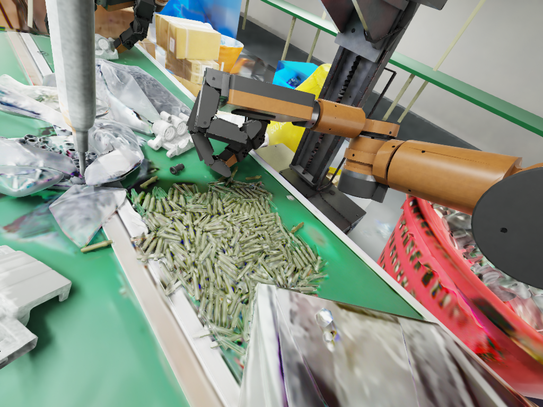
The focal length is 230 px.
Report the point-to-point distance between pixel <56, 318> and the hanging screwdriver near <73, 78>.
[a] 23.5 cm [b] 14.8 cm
[a]
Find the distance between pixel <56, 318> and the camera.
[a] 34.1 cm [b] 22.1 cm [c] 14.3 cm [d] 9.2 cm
[b]
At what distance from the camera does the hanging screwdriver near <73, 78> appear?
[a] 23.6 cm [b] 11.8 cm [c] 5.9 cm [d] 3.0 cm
[a]
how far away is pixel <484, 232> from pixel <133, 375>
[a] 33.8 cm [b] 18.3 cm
[a]
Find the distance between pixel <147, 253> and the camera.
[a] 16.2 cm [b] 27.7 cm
[b]
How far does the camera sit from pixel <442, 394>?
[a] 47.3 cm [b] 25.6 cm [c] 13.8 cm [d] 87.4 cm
[b]
